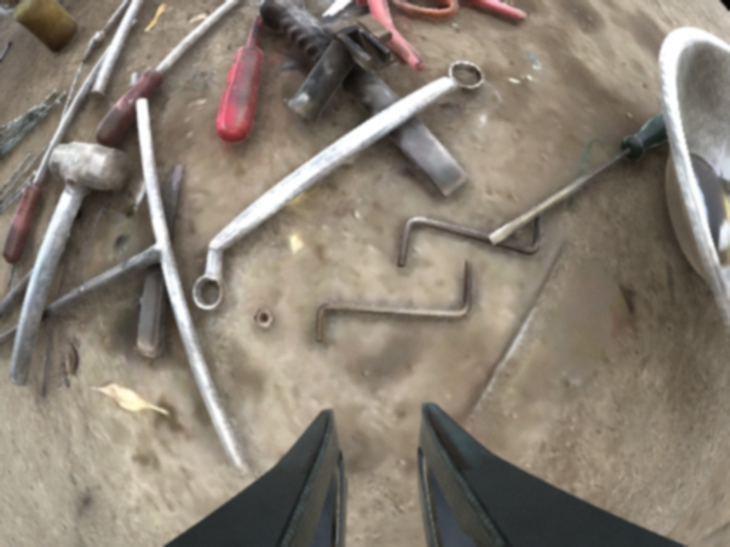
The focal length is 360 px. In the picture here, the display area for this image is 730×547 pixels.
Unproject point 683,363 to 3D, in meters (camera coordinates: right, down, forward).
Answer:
(0.311, 0.088, 0.242)

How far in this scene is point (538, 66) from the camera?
0.879 ft

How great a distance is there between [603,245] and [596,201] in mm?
38

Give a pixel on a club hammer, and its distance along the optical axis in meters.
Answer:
(87,163), 0.230 meters

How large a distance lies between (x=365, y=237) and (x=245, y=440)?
18.0 cm

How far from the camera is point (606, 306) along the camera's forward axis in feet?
0.806

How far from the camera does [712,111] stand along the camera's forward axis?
22.2cm

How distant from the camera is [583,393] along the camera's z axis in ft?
0.785

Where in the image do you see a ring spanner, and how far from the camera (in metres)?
(320, 168), 0.238 metres

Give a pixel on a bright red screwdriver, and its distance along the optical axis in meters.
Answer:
(241, 120), 0.241 meters

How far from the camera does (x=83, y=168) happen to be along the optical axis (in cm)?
22.9

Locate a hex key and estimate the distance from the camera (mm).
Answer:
(345, 308), 244 mm

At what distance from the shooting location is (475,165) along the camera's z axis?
25.8cm

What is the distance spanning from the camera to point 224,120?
237 mm

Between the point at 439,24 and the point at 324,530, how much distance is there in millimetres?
369

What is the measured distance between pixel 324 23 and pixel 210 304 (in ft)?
0.780

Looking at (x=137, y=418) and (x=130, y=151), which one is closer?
(x=137, y=418)

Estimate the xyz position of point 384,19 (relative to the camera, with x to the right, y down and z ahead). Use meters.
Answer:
(0.017, -0.218, 0.252)

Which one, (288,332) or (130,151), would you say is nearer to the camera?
(288,332)

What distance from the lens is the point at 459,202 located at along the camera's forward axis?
0.837 feet
